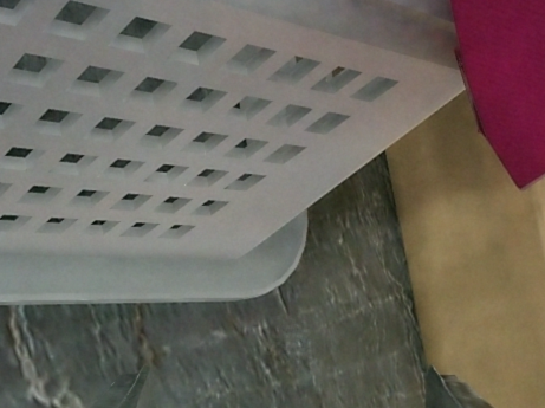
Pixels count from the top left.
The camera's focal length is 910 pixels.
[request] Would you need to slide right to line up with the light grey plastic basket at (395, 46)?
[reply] Yes.
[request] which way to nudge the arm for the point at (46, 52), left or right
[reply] Left.
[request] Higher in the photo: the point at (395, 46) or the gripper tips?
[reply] The point at (395, 46).
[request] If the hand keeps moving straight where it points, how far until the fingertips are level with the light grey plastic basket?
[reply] 5.5 centimetres.
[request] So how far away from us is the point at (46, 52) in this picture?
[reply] 13.5 centimetres.
